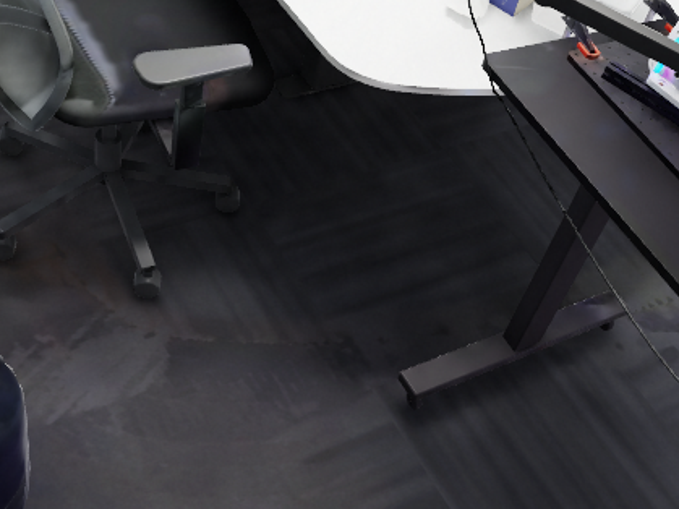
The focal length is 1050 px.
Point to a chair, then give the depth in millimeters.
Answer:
[154, 29], 2222 millimeters

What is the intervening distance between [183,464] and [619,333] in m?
1.148

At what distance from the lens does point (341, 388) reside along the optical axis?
2354 mm

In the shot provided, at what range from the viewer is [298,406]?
90.65 inches

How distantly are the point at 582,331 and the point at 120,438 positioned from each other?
1098mm

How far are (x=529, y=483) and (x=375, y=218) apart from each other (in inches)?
32.06

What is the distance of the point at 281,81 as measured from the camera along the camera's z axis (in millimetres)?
2988

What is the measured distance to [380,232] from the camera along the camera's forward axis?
269.1cm

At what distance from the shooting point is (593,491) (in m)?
2.291

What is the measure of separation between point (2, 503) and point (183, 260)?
85.6cm

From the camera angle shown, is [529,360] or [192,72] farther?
[529,360]

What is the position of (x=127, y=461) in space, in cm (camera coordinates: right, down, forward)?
(-43.6, 42.5, 214.1)

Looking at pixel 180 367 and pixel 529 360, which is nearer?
pixel 180 367

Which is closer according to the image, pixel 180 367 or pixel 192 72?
pixel 192 72

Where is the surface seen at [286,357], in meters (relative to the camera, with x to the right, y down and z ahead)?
(-0.122, 0.235, 2.382)

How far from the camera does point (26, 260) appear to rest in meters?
2.433

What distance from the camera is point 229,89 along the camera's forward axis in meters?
2.157

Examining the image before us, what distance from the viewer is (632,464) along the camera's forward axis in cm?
235.8
